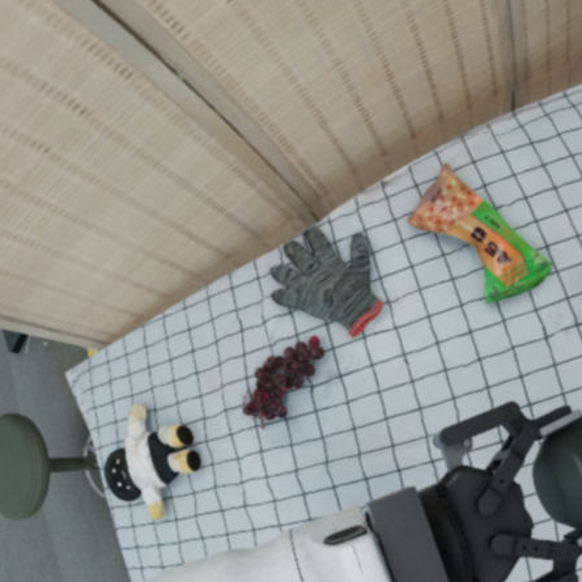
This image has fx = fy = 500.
1. Which one is more in the foreground, the grey knitted glove at (343,293) or the green stool at (13,449)?
the grey knitted glove
2. How far is the green stool at (13,449) from the grey knitted glove at (343,293)?
0.967 m
3. Distance of the spot at pixel (140,403) relative to the spot at pixel (168,90)?
0.514 m
4. What's the spatial distance between the spot at pixel (569,263) and the spot at pixel (406,154)?
0.406 m
5. Say the depth of the spot at pixel (140,403).
0.805 m
